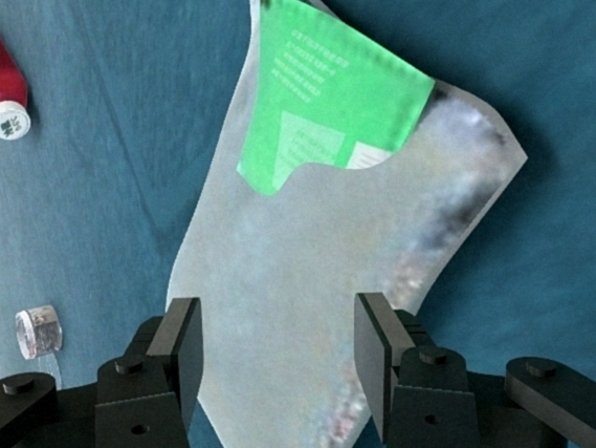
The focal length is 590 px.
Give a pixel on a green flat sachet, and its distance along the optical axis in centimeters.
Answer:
(351,121), 22.9 centimeters

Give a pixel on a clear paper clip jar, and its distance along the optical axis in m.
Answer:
(47, 331), 0.693 m

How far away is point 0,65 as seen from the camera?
0.670 m

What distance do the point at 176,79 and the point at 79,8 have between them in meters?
0.187

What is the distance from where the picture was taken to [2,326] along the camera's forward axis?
1003 mm

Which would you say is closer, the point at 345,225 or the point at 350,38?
the point at 350,38

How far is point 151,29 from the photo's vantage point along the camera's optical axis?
40.9cm

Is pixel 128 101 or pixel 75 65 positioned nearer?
pixel 128 101

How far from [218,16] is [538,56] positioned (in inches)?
8.01

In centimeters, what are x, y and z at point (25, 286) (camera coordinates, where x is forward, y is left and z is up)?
(82.4, 38.7, -8.9)

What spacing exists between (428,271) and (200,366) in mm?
102

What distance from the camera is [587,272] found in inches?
7.67

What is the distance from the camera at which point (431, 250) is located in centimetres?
21.6

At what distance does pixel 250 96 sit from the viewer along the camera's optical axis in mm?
297

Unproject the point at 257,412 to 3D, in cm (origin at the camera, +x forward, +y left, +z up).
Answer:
(32.4, 2.3, -10.4)

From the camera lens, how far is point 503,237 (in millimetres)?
217

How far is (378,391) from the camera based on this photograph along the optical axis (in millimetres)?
128

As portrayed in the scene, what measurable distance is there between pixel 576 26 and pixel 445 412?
149 millimetres
